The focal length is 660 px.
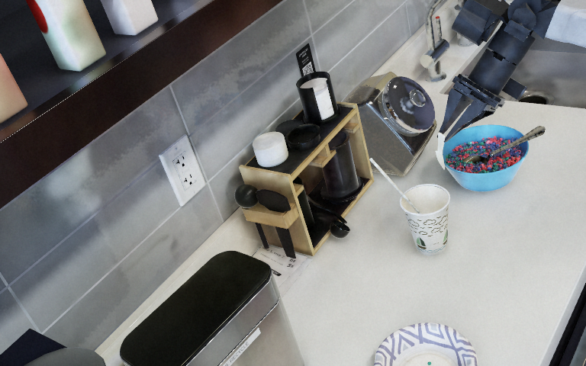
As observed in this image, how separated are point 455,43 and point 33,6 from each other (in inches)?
58.65

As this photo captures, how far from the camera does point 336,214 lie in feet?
4.382

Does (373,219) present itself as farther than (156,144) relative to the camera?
Yes

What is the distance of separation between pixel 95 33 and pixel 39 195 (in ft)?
1.339

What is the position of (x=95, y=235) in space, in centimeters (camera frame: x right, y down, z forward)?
(-31.2, 8.4, 104.2)

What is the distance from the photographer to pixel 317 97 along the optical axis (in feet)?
4.199

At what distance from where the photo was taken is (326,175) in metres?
1.346

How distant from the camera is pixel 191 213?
1.204m

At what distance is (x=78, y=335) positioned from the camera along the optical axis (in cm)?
104.9

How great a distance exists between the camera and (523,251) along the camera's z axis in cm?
116.9

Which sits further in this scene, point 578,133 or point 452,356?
point 578,133

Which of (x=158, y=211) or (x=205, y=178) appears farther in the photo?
(x=205, y=178)

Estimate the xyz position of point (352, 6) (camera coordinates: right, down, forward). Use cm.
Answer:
(13.7, -40.3, 150.6)

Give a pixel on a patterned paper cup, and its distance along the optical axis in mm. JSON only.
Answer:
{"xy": [430, 207], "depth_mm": 1225}

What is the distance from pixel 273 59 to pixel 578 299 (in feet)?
2.350

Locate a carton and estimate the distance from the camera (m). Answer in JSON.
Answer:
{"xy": [70, 32], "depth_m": 0.598}

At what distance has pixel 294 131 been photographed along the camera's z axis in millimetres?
1291

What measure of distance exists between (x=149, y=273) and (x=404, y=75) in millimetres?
897

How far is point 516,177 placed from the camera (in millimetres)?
1338
